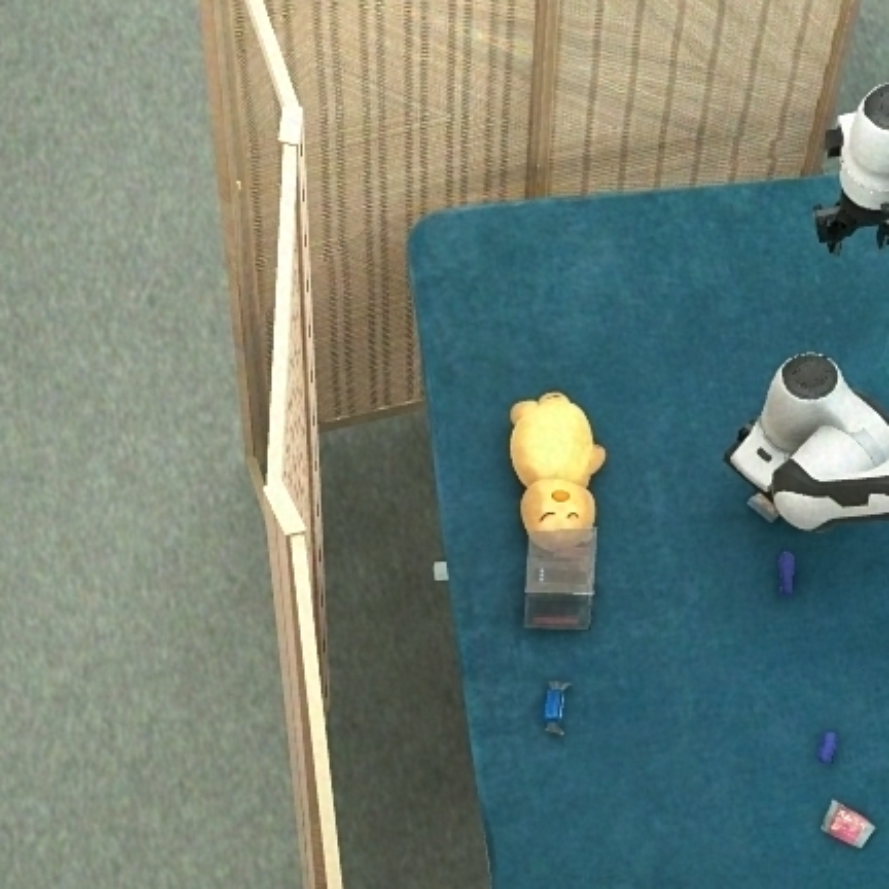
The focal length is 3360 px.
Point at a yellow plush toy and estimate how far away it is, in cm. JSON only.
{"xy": [546, 447], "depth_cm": 435.7}
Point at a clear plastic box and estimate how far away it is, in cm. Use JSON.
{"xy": [550, 603], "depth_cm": 428.0}
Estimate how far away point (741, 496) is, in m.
4.459
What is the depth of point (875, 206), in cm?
412.3
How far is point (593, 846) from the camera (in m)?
4.227
